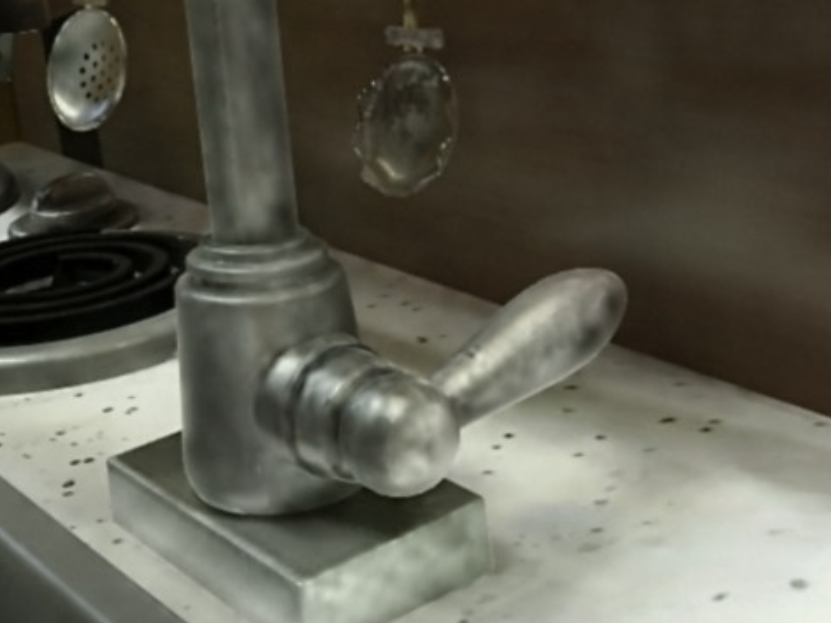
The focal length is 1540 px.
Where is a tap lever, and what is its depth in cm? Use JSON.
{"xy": [547, 334], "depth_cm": 33.2}
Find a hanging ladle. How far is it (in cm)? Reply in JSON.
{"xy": [408, 95], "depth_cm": 43.0}
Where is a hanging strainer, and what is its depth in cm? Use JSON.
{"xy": [72, 32], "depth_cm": 57.0}
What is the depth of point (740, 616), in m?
0.319
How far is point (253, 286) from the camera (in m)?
0.331
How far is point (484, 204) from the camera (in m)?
0.500
